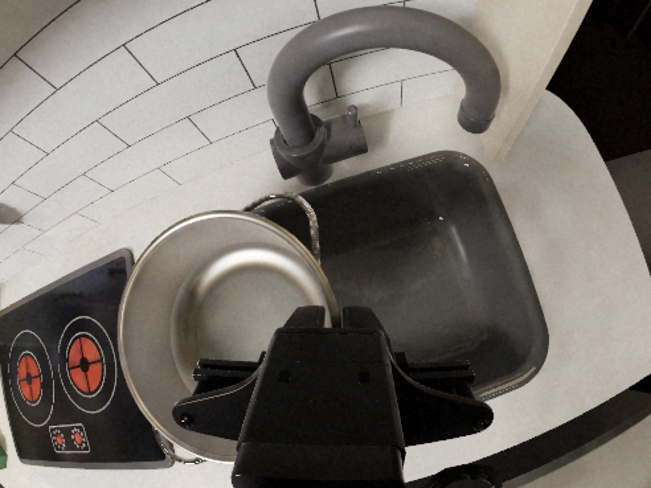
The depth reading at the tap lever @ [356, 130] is 21.9 centimetres.
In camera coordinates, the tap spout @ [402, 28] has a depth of 11.8 centimetres.
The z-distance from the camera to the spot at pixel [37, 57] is 11.7 centimetres.
